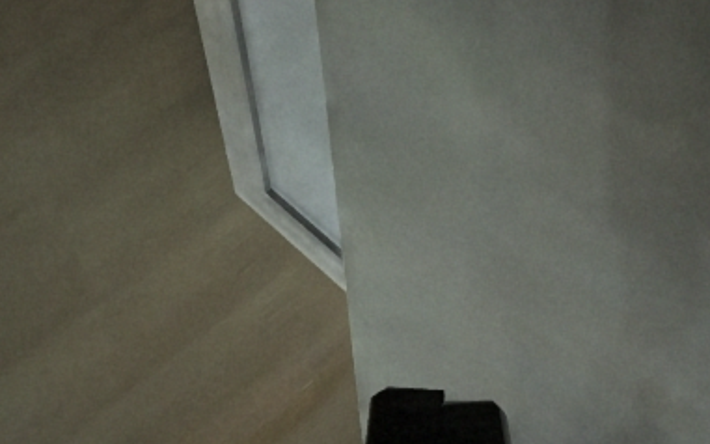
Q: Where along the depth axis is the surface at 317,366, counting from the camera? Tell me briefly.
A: I'd estimate 6.7 ft.
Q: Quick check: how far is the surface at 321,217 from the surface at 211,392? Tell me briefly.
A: 2.3 ft or so.
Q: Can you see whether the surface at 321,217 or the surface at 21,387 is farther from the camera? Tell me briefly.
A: I'd go with the surface at 21,387.
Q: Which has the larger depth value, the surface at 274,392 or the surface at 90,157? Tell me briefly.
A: The more distant is the surface at 274,392.
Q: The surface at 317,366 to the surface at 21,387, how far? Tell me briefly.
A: The distance is about 2.2 ft.
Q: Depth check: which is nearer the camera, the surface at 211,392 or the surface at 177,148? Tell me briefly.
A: The surface at 177,148 is closest.
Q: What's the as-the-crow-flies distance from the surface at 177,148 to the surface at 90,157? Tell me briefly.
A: The distance is about 0.4 ft.
